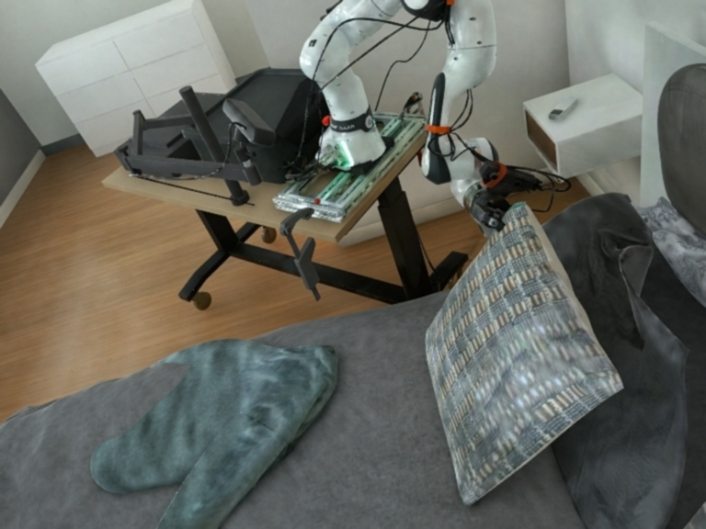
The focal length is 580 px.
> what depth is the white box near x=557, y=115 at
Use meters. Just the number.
1.82
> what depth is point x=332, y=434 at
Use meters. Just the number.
1.41
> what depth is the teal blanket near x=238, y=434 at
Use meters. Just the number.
1.39
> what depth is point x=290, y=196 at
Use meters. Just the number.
1.70
